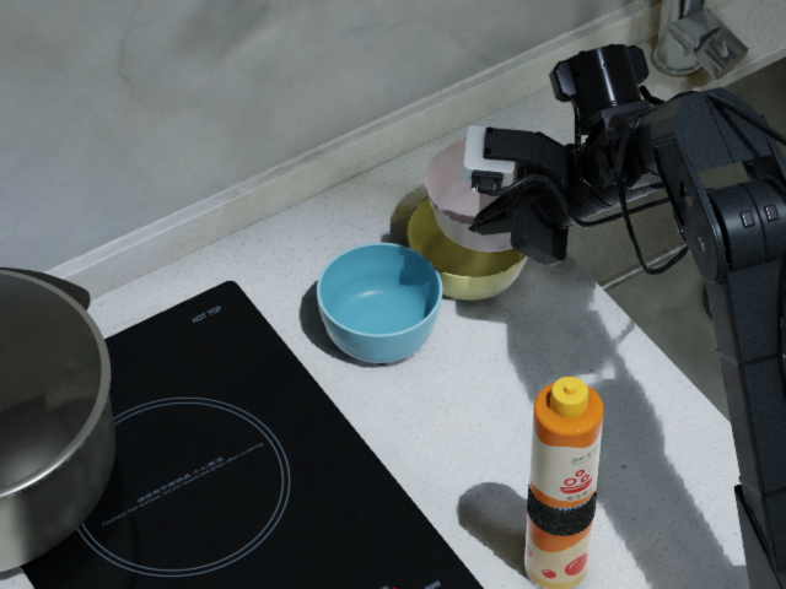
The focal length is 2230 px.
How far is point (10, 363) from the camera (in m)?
1.80
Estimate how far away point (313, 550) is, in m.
1.86
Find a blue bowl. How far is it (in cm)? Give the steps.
Pixel: (383, 302)
Edge pixels: (318, 303), (440, 303)
Size in pixels = 440 - 318 = 122 px
Real size ≈ 11.2 cm
Depth = focal length · real size / size in pixels = 2230 · 11.2 / 122 = 204.7 cm
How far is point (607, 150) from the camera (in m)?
1.76
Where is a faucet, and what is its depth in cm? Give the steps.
Pixel: (726, 54)
Edge pixels: (705, 68), (736, 36)
Size in pixels = √((736 - 705)² + (68 - 36)²) = 45 px
Real size ≈ 4.3 cm
Depth = focal length · real size / size in pixels = 2230 · 4.3 / 45 = 213.1 cm
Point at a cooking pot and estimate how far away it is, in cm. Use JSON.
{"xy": [80, 486], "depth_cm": 181.6}
